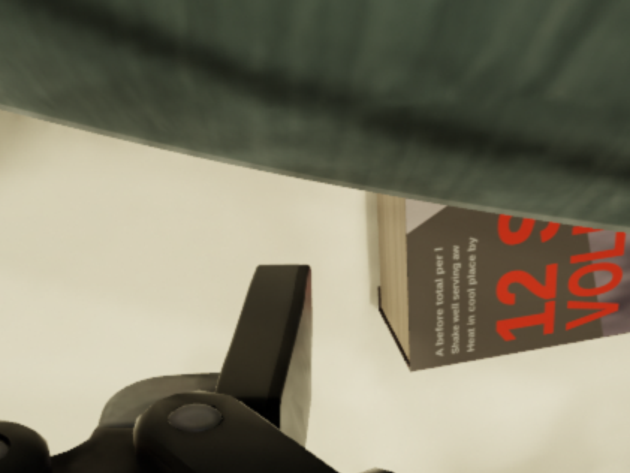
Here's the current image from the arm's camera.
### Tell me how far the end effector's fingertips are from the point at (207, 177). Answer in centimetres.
9.6 cm

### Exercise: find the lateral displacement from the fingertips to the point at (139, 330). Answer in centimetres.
8.8 cm to the left

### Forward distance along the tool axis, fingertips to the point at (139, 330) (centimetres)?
6.7 cm

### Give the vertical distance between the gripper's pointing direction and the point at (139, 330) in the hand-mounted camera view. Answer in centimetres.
3.8 cm down

